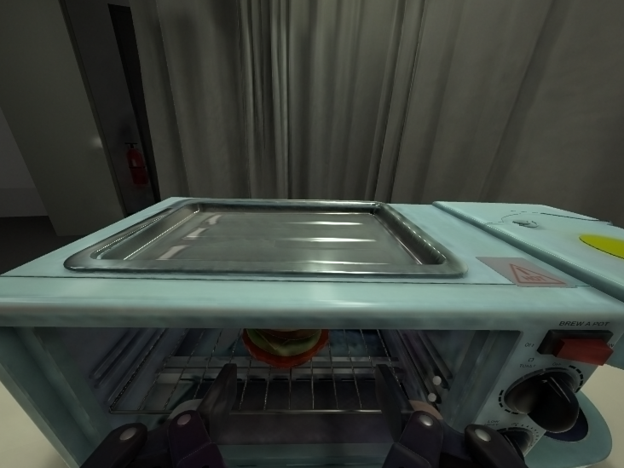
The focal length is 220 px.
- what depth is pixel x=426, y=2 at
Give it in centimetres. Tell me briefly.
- Depth: 106.2 cm.
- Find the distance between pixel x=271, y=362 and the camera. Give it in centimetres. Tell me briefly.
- Approximately 17.4 cm.
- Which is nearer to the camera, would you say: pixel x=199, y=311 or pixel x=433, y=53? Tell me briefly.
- Looks like pixel x=199, y=311.
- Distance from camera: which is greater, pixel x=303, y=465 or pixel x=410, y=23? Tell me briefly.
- Pixel x=410, y=23, it's more distant.
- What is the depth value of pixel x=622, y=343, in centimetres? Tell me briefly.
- The camera is 14.2 cm from pixel x=622, y=343.
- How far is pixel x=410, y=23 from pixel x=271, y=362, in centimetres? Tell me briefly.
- Just about 161.0 cm.
